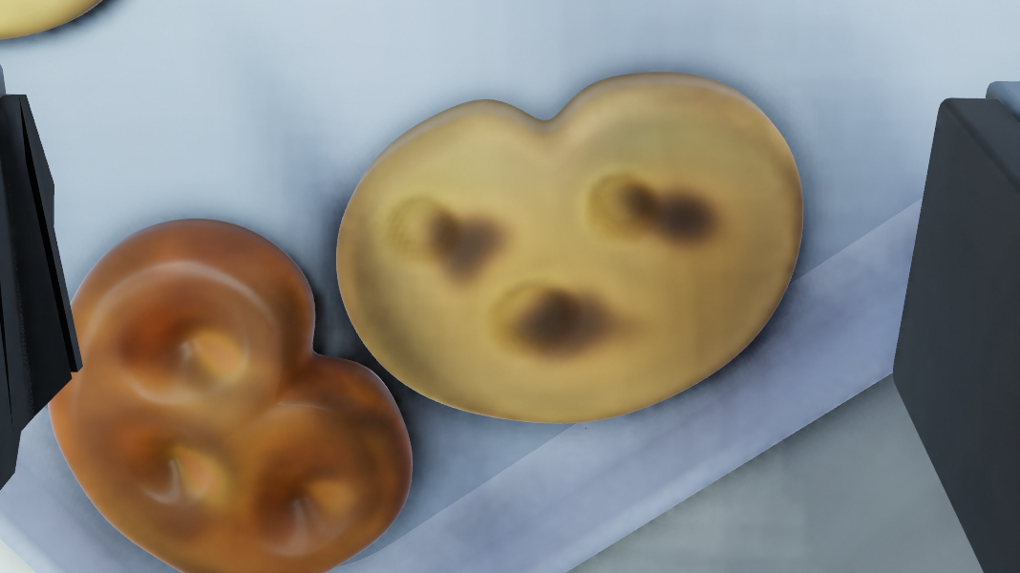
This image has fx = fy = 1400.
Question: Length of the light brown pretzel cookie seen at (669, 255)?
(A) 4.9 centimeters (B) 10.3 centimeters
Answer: (A)

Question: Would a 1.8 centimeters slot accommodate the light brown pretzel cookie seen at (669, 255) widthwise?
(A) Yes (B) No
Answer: (B)

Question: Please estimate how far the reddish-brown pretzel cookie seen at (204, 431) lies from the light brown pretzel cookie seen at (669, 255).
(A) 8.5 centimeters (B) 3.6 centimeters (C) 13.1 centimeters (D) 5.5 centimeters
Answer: (D)

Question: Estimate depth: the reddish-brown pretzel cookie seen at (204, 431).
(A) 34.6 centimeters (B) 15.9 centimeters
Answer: (B)

